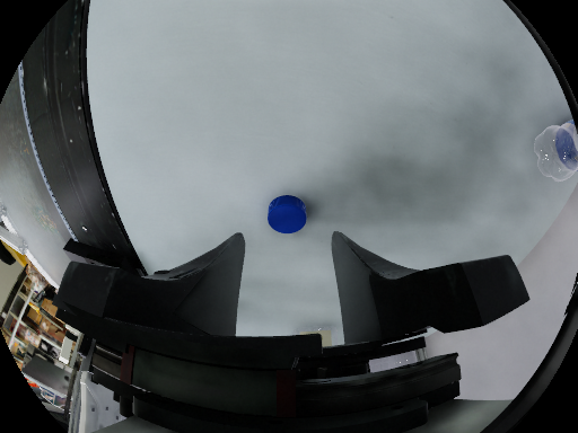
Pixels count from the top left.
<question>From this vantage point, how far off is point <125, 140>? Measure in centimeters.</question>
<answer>It's about 12.5cm away.</answer>
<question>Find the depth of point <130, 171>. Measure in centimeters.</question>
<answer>14.4cm, roughly.</answer>
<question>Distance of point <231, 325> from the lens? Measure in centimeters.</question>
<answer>About 11.0cm from the camera.</answer>
